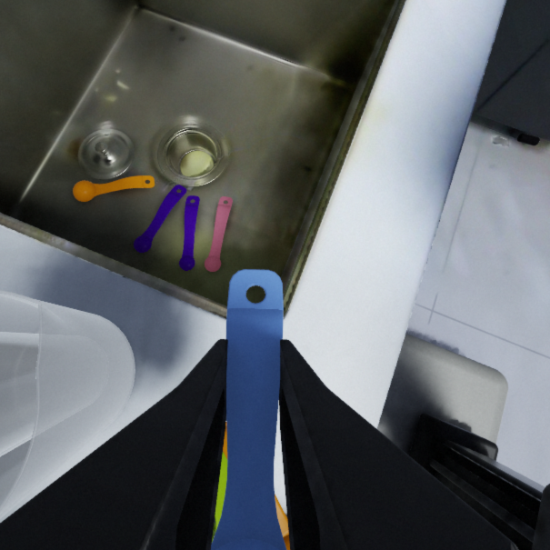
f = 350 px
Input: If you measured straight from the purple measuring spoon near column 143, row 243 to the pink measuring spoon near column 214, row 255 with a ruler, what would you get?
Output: 9.4 cm
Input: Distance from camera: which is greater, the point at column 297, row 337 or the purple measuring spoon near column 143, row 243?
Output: the purple measuring spoon near column 143, row 243
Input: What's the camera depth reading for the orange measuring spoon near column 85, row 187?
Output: 45.3 cm
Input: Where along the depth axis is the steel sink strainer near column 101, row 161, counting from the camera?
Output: 46.8 cm
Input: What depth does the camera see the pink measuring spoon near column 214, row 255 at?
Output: 46.3 cm
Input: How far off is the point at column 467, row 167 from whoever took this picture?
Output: 113.1 cm
